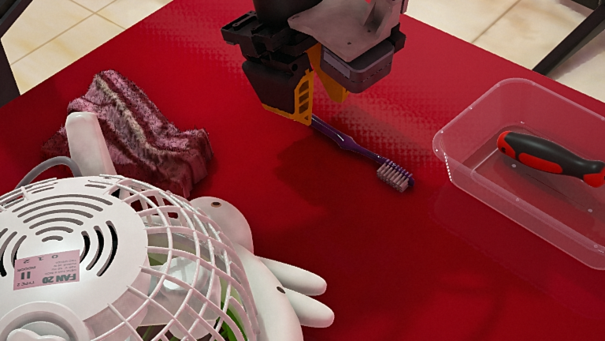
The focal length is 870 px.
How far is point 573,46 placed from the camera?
1.874 meters

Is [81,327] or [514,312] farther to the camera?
[514,312]

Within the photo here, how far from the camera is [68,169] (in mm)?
711

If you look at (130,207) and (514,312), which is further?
(514,312)

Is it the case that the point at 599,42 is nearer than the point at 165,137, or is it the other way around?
the point at 165,137

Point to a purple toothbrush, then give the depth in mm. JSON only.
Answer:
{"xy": [393, 173], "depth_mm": 688}

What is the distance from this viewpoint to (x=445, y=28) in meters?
2.019

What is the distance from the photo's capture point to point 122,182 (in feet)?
1.697

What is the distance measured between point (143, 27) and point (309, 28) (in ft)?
0.924

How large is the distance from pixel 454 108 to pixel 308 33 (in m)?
0.180

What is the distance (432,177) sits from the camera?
27.31 inches

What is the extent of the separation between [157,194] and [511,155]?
30.6cm

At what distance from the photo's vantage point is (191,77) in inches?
31.27

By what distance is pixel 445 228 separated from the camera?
65.6cm

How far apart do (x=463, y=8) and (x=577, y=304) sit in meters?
1.555

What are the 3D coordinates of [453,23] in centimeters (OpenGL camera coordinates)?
(35.3, 34.3, -203.1)

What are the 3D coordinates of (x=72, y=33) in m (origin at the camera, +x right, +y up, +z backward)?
(-0.547, 0.325, -2.069)

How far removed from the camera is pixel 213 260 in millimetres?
488
